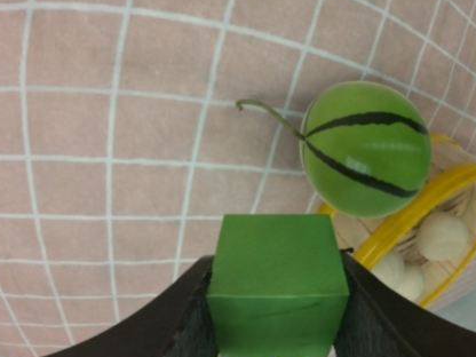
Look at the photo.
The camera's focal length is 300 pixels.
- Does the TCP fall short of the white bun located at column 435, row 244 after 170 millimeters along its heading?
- No.
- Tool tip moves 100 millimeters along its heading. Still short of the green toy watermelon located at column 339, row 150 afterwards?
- No.
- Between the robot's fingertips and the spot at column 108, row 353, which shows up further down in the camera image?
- The spot at column 108, row 353.
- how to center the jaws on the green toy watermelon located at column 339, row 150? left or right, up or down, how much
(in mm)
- 30 millimeters right and 33 millimeters up.
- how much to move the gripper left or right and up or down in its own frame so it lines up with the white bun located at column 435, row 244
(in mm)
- 149 millimeters right and 65 millimeters down.
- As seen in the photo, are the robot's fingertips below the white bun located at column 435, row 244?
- Yes.
